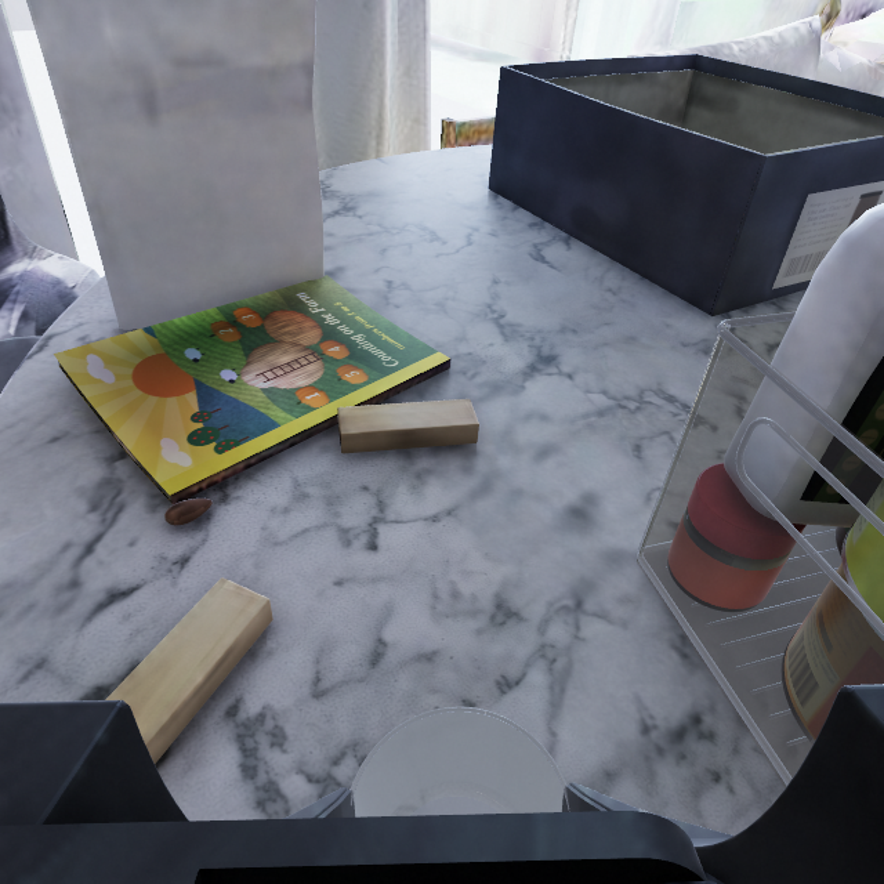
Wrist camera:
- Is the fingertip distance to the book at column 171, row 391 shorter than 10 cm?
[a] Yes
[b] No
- b
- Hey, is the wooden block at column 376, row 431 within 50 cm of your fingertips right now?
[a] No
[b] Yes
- b
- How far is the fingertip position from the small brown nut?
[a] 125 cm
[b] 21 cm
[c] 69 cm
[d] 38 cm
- b
